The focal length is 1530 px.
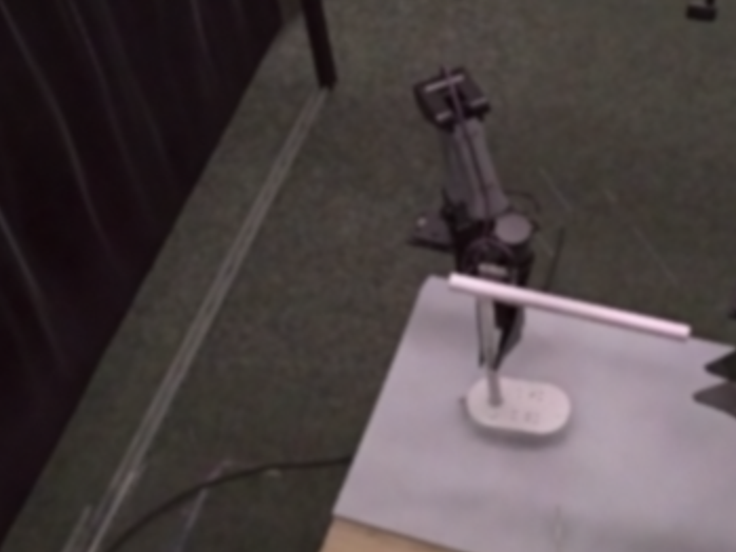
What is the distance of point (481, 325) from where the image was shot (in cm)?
241.1

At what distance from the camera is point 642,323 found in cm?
230.1

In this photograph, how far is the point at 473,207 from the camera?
8.382 ft

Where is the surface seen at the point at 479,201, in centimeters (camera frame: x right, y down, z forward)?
(18.7, -12.5, 254.3)

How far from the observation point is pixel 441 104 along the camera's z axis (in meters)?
2.495

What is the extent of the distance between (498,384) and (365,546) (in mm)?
344

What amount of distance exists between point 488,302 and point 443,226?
1.700 feet

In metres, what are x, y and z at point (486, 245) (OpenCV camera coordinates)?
(0.199, -0.052, 2.569)

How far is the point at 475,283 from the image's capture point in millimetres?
2336

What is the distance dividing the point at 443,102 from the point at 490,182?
0.157 m

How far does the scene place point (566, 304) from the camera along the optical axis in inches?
91.22

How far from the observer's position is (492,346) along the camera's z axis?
2.456 meters

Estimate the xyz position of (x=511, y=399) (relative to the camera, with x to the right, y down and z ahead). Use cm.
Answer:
(24.4, 20.8, 261.4)

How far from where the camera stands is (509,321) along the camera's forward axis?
247.0cm

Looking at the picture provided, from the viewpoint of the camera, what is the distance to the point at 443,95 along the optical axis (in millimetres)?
2528
